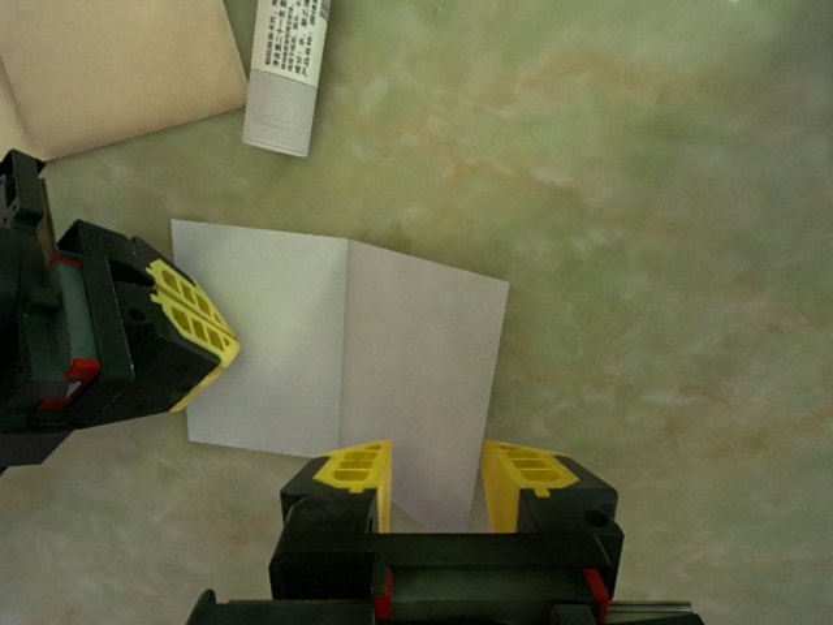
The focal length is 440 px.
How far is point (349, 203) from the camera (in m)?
0.198
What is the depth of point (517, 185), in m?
0.190
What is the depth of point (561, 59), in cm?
17.3
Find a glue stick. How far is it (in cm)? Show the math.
Location: (281, 44)
Opposite edges: (254, 35), (323, 45)
Apparent span = sqrt((323 - 254)^2 + (45 - 35)^2) = 70 px
Actual span ≈ 2.5 cm
Distance = focal length * actual span / apparent span = 440 * 2.5 / 70 = 15.7 cm
